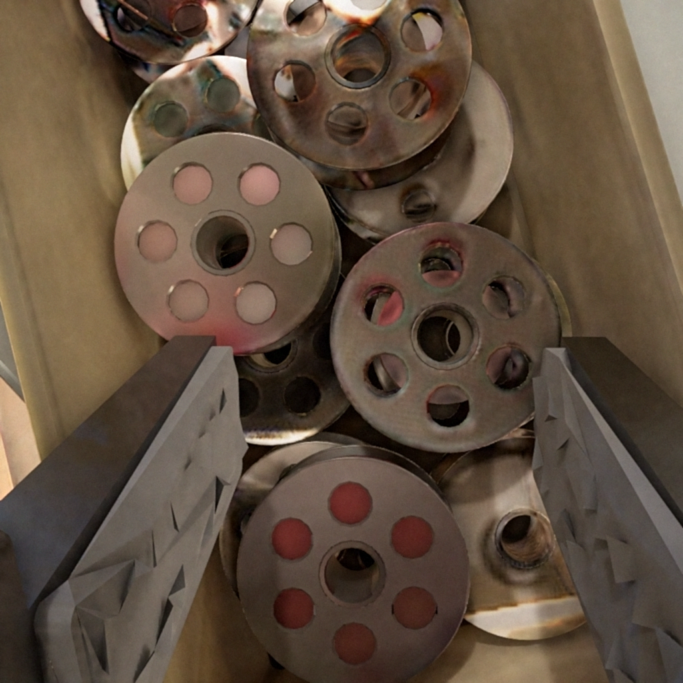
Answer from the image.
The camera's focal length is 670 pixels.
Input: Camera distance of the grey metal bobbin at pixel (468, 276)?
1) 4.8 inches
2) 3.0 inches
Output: 2
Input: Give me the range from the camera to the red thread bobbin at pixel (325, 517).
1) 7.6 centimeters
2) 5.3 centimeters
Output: 1
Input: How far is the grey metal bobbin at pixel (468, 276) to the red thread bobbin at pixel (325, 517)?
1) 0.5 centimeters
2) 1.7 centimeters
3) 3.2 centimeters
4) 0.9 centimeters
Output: 3
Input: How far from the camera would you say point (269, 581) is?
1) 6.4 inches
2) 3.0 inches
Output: 2
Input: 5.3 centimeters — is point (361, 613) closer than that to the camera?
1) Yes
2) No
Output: 2
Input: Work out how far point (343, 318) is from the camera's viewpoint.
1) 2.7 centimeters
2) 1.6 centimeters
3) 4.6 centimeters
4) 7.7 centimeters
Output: 4
